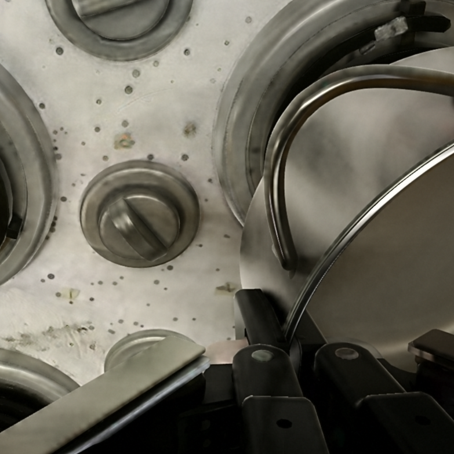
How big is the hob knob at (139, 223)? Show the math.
Actual span ≈ 3.5 cm
Endpoints: (98, 220), (179, 227)
Span in pixels = √((179 - 98)² + (227 - 220)²) = 81 px
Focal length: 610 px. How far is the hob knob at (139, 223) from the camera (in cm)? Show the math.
Depth = focal length · actual span / span in pixels = 610 · 3.5 / 81 = 26.4 cm
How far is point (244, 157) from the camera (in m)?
0.246
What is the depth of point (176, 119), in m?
0.248
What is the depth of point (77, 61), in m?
0.234
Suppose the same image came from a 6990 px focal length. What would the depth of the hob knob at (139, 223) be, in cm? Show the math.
Depth = focal length · actual span / span in pixels = 6990 · 3.5 / 81 = 302.0 cm
